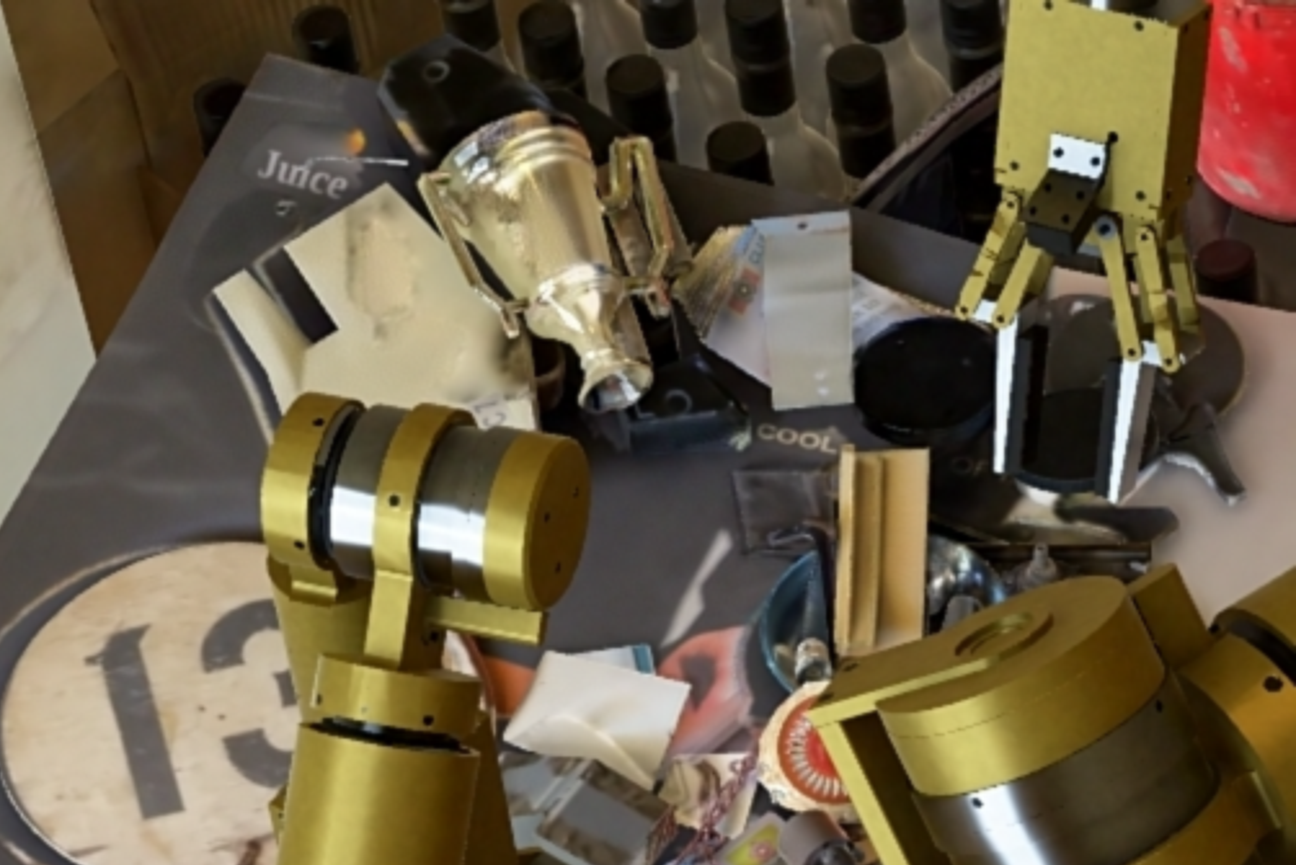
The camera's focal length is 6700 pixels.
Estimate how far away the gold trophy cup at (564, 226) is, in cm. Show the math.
Actual size ≈ 14.8 cm
Edge pixels: (509, 116), (647, 392)
Size in the image = √((647 - 509)² + (392 - 116)²) = 309 px
Depth = focal length · actual size / size in the image = 6700 · 14.8 / 309 = 320.9 cm
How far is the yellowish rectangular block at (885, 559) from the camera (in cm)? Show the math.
Actual size ≈ 4.2 cm
Edge pixels: (836, 558), (926, 561)
Size in the image = √((926 - 836)² + (561 - 558)²) = 90 px
Depth = focal length · actual size / size in the image = 6700 · 4.2 / 90 = 312.7 cm
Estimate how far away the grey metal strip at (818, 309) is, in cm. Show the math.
Actual size ≈ 4.2 cm
Edge pixels: (764, 315), (851, 306)
Size in the image = √((851 - 764)² + (315 - 306)²) = 87 px
Depth = focal length · actual size / size in the image = 6700 · 4.2 / 87 = 323.4 cm
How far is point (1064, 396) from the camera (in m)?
3.166
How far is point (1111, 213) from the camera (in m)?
3.017
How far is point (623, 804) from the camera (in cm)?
302.4
